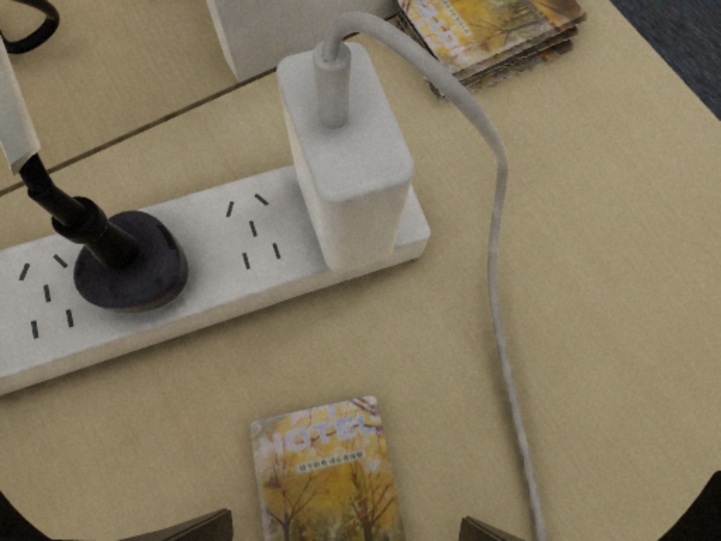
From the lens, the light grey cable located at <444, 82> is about 9.2 centimetres away.
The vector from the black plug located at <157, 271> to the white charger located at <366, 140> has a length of 8.9 centimetres.
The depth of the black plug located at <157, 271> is 16.5 centimetres.
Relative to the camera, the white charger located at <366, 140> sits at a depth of 13.1 centimetres.
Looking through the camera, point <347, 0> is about 23.5 centimetres away.
